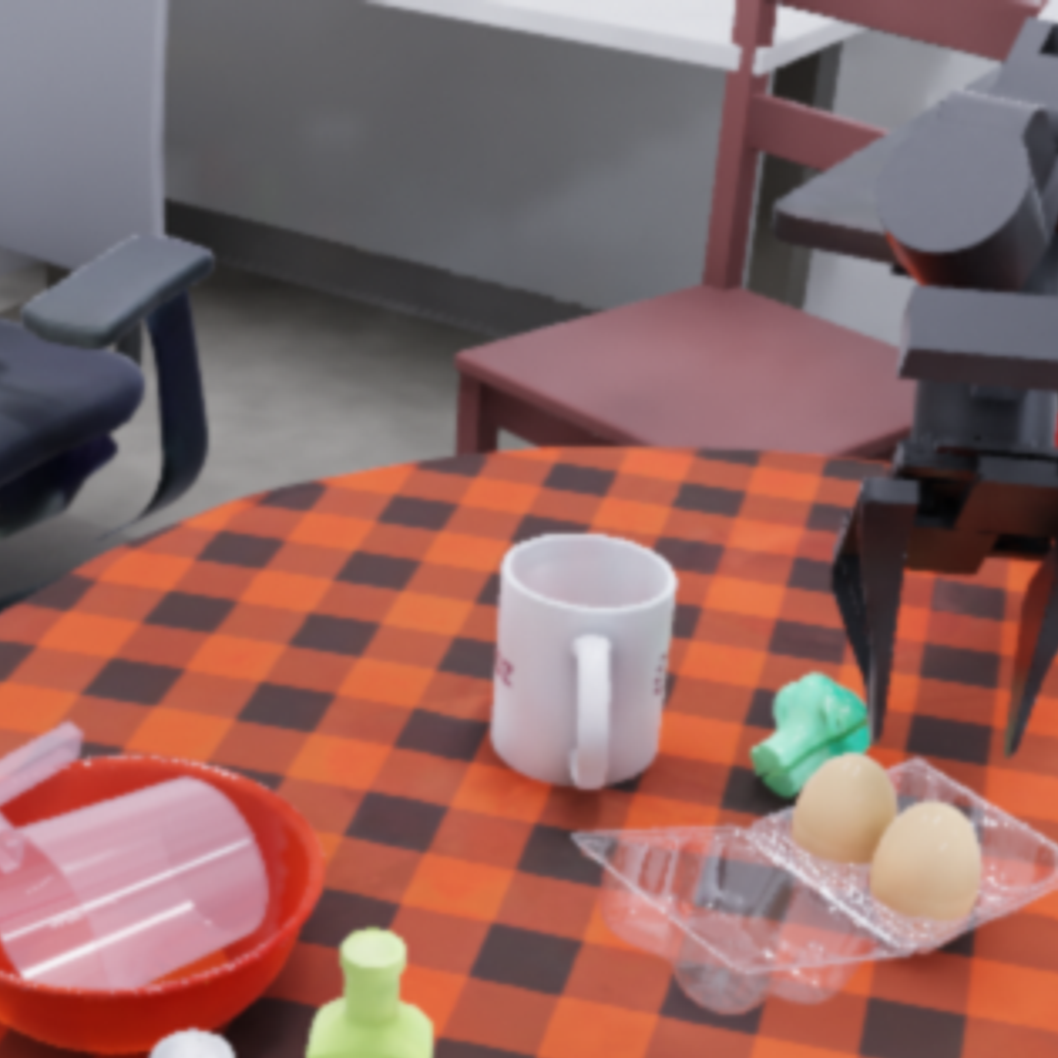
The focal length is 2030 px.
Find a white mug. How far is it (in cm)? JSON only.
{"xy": [602, 633], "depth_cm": 92.2}
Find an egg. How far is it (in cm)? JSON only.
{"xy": [908, 861], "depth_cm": 84.0}
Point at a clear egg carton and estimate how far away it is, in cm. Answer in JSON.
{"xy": [710, 911], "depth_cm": 88.5}
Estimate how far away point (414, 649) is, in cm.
107.8
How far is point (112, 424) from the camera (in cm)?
206.0
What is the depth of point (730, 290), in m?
2.43
